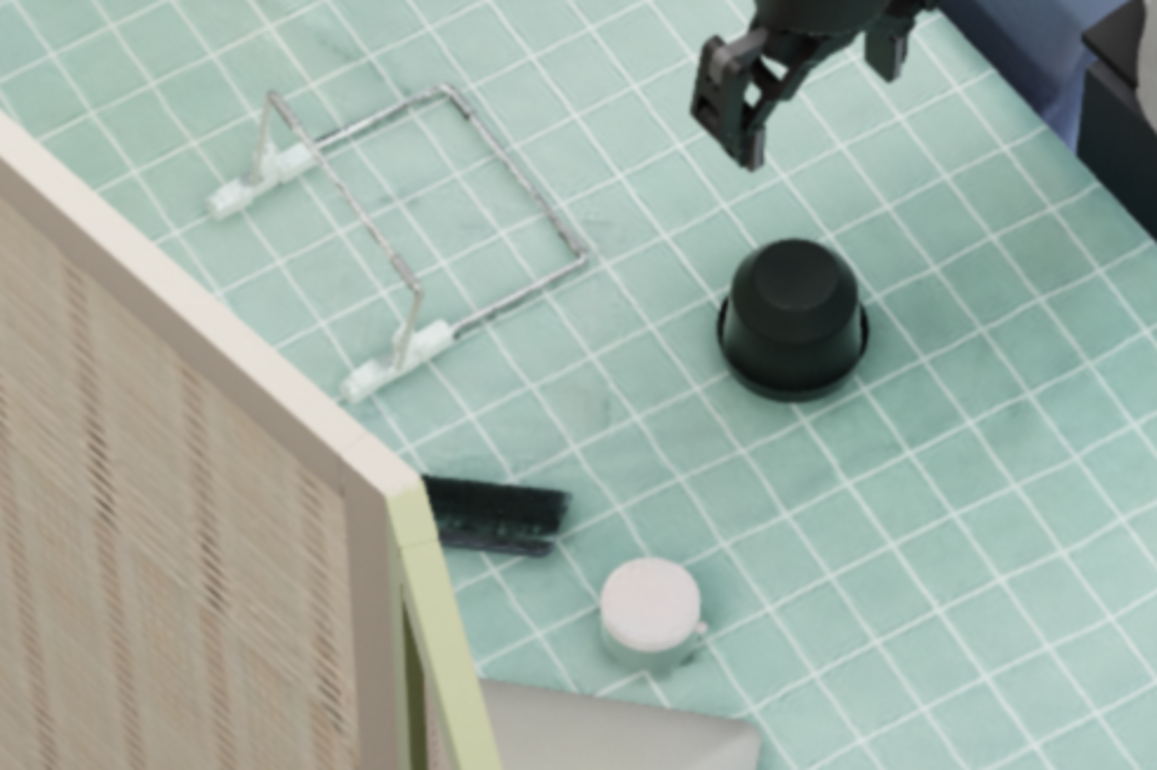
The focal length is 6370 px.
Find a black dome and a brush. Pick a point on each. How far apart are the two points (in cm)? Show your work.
Black dome: at (781, 326), depth ≈ 344.2 cm
Brush: at (517, 509), depth ≈ 342.1 cm
Gap across the image ≈ 17.3 cm
Depth gap = 344.2 − 342.1 = 2.1 cm
Straight-line distance = √(gap across the image² + depth gap²) = √(17.3² + 2.1²) = 17.4 cm
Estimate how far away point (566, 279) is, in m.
3.534
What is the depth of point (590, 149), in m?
3.584
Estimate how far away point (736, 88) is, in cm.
318.3
